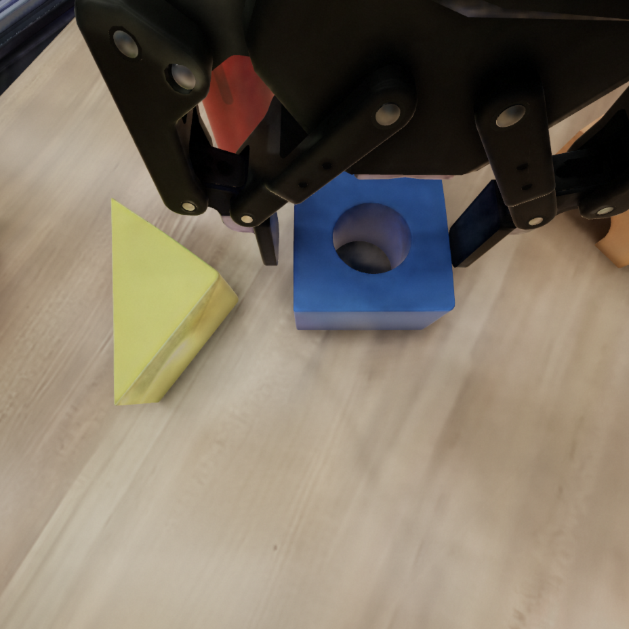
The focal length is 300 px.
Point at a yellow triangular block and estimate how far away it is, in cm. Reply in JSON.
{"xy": [188, 305], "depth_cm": 13.9}
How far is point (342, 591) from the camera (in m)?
0.146
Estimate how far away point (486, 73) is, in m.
0.062
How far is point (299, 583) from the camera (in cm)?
14.7
